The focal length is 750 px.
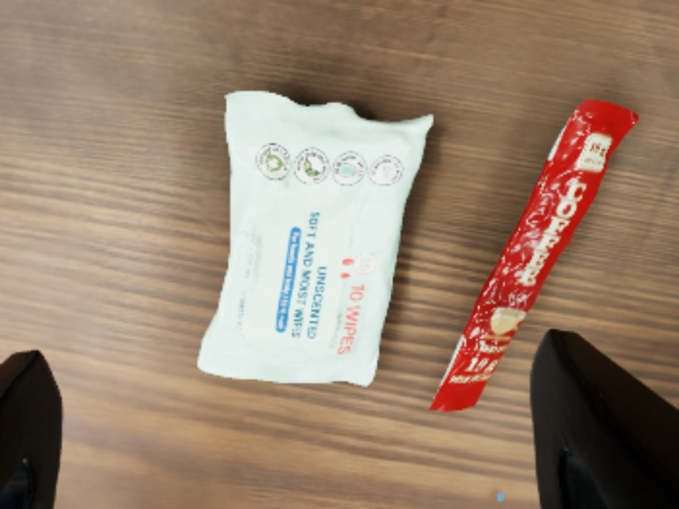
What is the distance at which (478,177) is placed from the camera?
325mm

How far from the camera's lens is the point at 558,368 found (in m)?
0.093

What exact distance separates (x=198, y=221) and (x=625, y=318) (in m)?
0.200

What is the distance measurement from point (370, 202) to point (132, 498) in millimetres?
202

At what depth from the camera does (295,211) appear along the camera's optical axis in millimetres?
289

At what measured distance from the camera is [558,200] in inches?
12.38

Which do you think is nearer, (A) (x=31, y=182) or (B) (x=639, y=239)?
(A) (x=31, y=182)

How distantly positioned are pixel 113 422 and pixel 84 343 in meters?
0.045

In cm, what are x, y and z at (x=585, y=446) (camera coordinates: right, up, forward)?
(2.6, -2.0, 8.5)

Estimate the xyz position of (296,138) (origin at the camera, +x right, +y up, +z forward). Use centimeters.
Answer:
(-1.6, 4.4, 27.8)

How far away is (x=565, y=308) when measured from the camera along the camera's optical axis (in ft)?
1.168

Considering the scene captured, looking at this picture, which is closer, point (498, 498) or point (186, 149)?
point (186, 149)

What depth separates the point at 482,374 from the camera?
35.5 cm

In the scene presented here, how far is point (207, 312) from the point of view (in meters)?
0.339

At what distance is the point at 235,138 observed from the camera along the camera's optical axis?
275 mm

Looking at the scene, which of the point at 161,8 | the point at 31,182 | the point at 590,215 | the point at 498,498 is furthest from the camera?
the point at 498,498

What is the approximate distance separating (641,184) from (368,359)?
13.9 cm

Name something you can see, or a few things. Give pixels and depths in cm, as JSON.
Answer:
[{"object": "wet wipes packet", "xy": [293, 250], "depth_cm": 29.8}, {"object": "red coffee stick", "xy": [579, 184], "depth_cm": 31.3}]
